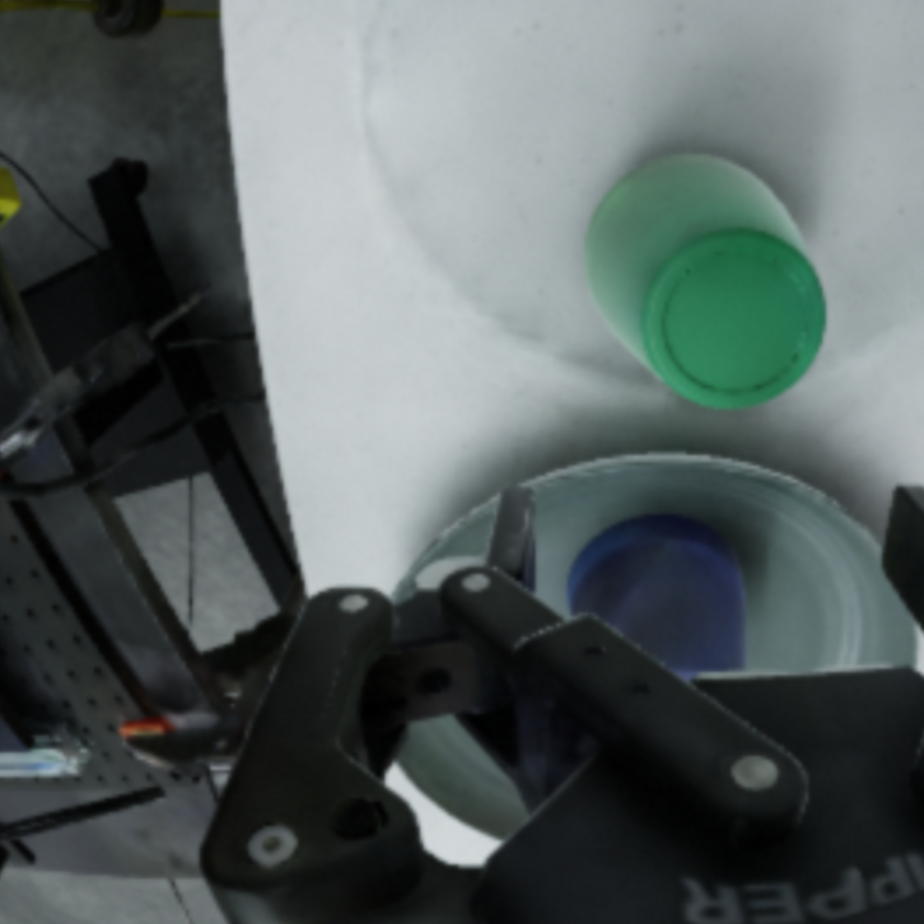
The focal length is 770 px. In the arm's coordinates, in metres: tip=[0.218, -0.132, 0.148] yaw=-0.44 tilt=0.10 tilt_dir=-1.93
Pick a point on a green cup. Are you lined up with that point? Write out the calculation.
Green cup: at (673, 229)
Where the gripper would land: (667, 379)
Error right in the picture ≈ -0.002 m
Error up in the picture ≈ 0.051 m
Picture right, in the arm's axes = (cos(yaw), sin(yaw)) = (cos(-0.44), sin(-0.44)) = (0.905, -0.426)
Picture up, in the arm's axes = (-sin(yaw), cos(yaw)) = (0.426, 0.905)
Move = error right × picture right + error up × picture up = -0.002 × (0.905, -0.426) + 0.051 × (0.426, 0.905) = (0.020, 0.047) m
New position = tip + move = (0.218, -0.132) + (0.020, 0.047) = (0.238, -0.085) m
Length of the move = √(0.020² + 0.047²) = 0.051 m
Lined up (within 0.02 m)? 0.051 ≥ 0.02, so no
